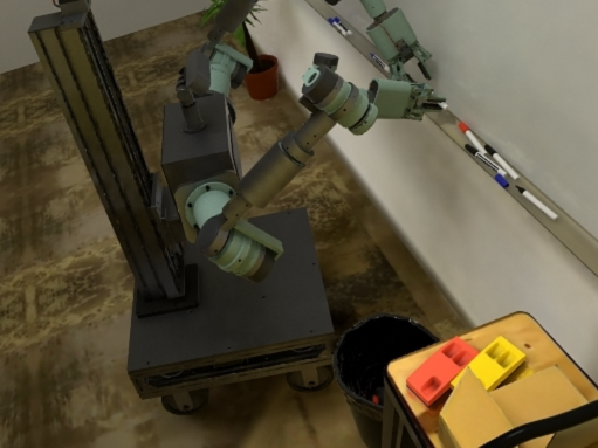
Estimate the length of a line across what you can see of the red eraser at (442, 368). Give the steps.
Physical span ≈ 5.8 cm
Opposite edges: (430, 356), (453, 379)
Span in pixels = sqrt((453 - 430)^2 + (379 - 356)^2) = 33 px
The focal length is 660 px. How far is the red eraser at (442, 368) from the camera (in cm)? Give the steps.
Distance from the camera = focal length * physical span / span in pixels = 660 * 5.8 / 33 = 116.0 cm
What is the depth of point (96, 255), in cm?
277.5
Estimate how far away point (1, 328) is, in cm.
254.5
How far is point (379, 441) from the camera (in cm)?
180.5
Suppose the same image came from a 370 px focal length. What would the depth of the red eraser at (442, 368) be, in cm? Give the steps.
Distance from the camera = focal length * physical span / span in pixels = 370 * 5.8 / 33 = 65.0 cm
